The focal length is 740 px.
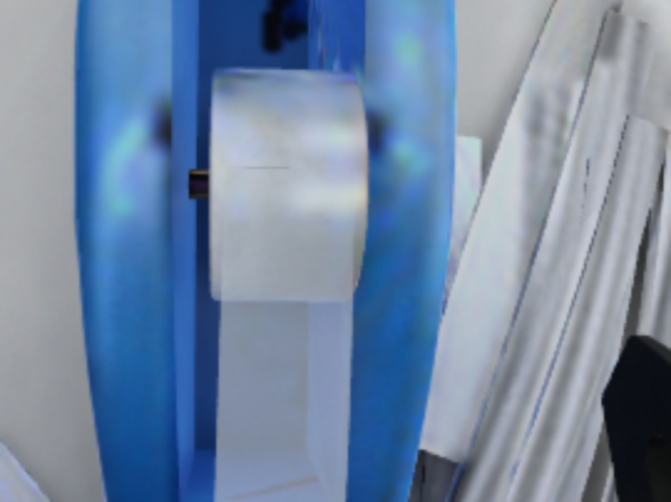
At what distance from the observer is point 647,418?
0.096 meters

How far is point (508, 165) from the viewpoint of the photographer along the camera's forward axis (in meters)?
0.201

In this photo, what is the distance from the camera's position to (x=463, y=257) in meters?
0.196

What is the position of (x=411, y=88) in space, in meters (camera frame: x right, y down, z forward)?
(0.012, -0.025, 0.113)

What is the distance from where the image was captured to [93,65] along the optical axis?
0.106 meters

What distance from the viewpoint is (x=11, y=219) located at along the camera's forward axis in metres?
0.188

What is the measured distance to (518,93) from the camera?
20.4 cm

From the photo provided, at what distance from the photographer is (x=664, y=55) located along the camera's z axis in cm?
21.8

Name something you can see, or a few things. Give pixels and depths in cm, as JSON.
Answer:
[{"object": "blue tape dispenser", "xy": [267, 16], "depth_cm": 18.6}]

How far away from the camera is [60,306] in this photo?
0.621ft
